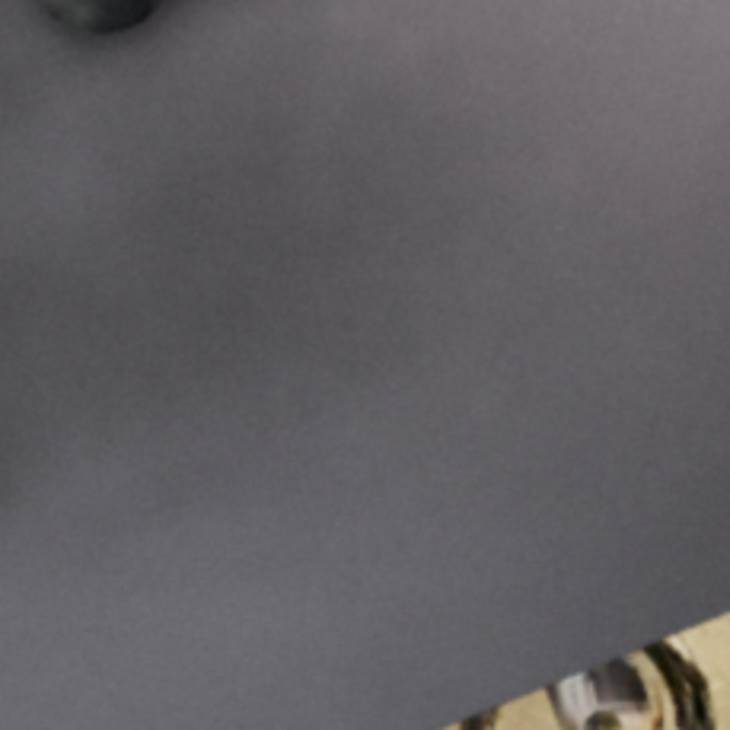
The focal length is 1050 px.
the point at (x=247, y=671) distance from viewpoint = 18.4 in
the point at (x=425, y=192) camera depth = 19.7 in
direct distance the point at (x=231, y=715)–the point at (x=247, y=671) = 0.8 in
